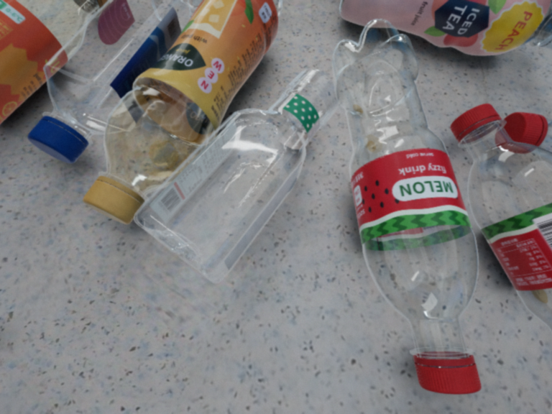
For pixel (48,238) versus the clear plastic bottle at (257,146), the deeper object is pixel (48,238).
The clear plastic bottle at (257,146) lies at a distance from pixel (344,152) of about 10 cm.
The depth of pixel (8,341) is 17 cm.
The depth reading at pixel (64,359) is 17 cm.
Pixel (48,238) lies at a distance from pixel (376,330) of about 23 cm.
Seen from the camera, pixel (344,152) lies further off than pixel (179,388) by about 7 cm.
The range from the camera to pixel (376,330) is 19 cm.
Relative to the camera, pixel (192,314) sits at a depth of 18 cm.
